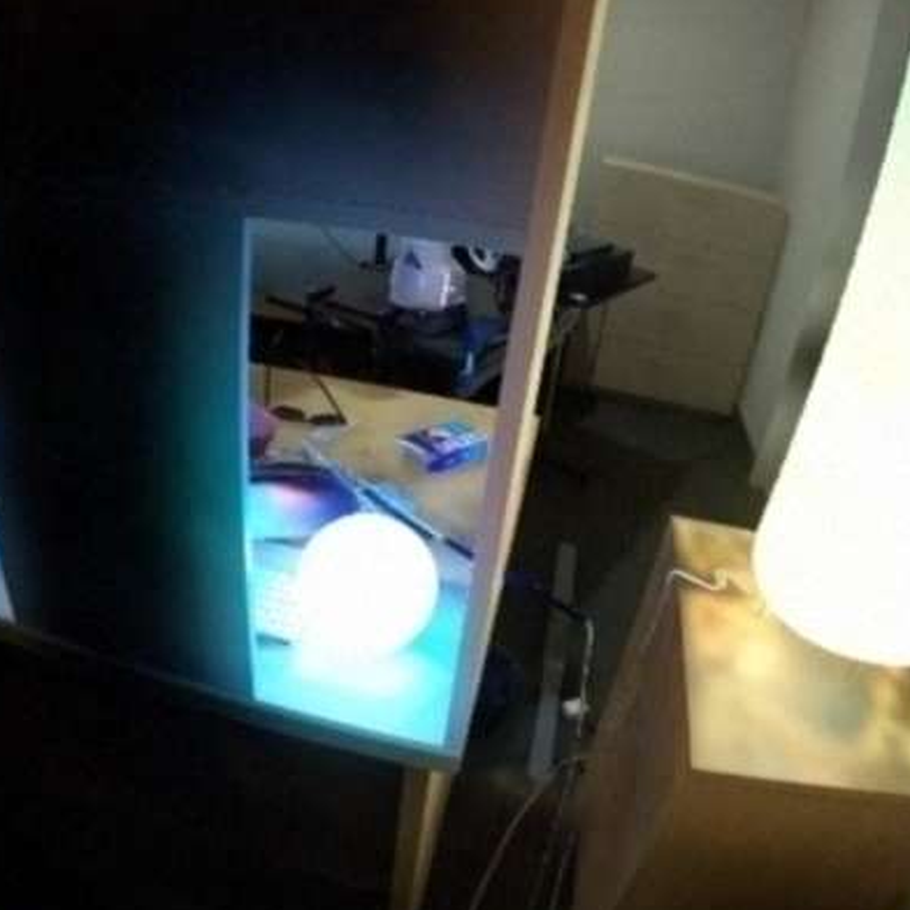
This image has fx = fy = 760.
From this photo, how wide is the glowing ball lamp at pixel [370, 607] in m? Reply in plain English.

The breadth of the glowing ball lamp at pixel [370, 607] is about 0.138 meters.

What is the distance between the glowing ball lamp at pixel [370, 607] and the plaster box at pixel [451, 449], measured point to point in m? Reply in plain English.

The plaster box at pixel [451, 449] lies at a distance from the glowing ball lamp at pixel [370, 607] of about 0.486 meters.

